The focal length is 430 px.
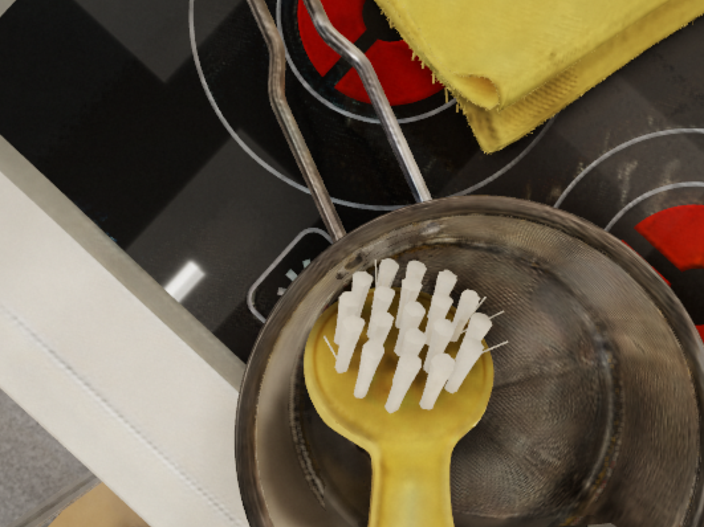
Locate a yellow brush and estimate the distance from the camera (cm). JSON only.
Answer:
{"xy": [405, 348], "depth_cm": 8.0}

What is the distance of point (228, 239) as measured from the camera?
120 mm

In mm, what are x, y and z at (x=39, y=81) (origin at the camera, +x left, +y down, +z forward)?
(84, -49, 125)

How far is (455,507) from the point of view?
0.361 feet

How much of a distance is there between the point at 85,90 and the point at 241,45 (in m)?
0.044

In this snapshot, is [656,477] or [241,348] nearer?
[656,477]

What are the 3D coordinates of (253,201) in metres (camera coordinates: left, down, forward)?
(0.026, -0.016, 0.120)

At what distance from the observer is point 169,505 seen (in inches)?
4.80

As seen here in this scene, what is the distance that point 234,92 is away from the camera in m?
0.122

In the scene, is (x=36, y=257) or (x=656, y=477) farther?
(x=36, y=257)

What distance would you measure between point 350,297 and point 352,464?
2.10 inches

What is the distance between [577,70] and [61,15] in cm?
13.9

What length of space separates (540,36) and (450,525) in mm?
116

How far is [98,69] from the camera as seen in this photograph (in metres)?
0.125

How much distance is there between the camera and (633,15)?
0.108m

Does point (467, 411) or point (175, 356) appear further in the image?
point (175, 356)

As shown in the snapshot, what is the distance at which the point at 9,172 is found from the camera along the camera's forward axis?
12.5cm

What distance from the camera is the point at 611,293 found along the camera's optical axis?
94 millimetres
